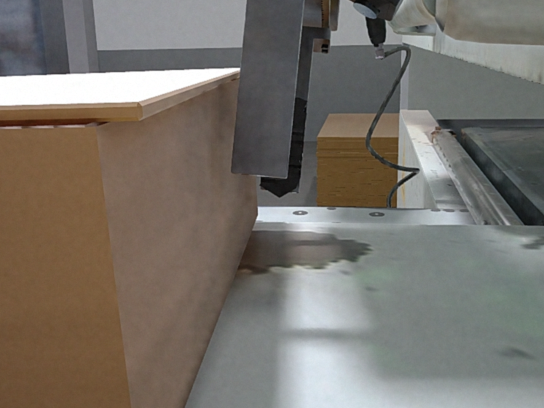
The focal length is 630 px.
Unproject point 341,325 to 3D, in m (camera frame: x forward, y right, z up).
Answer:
(0.231, 0.025, -0.044)

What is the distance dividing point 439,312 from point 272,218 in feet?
1.902

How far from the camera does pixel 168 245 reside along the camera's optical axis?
167 mm

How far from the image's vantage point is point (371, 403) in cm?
17.9

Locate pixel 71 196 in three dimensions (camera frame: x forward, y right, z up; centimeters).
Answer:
(12.0, -3.8, 0.1)

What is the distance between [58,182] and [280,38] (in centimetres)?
12.7

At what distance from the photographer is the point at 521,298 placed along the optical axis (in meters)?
0.251

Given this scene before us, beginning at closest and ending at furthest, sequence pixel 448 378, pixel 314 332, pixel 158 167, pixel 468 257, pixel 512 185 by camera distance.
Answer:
pixel 158 167 → pixel 448 378 → pixel 314 332 → pixel 468 257 → pixel 512 185

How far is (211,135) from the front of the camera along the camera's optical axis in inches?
9.34

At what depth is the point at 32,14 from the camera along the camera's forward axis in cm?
102.3

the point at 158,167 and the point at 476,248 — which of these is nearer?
the point at 158,167

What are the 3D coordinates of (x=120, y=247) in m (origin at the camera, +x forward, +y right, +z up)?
(0.128, -0.031, -0.009)

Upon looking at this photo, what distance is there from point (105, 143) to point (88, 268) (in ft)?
0.080

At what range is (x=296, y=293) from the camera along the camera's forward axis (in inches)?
10.31

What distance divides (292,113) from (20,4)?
93.7 cm

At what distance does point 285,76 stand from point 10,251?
0.420 ft

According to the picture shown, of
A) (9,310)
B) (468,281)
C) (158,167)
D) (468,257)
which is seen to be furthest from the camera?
(468,257)

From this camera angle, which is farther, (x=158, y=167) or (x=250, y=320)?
(x=250, y=320)

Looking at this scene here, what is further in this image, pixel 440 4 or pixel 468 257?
pixel 440 4

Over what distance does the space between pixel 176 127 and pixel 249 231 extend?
0.167 metres

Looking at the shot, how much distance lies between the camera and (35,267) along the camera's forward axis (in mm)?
125

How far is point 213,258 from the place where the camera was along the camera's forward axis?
0.759 feet

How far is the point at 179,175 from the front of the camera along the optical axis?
182 millimetres
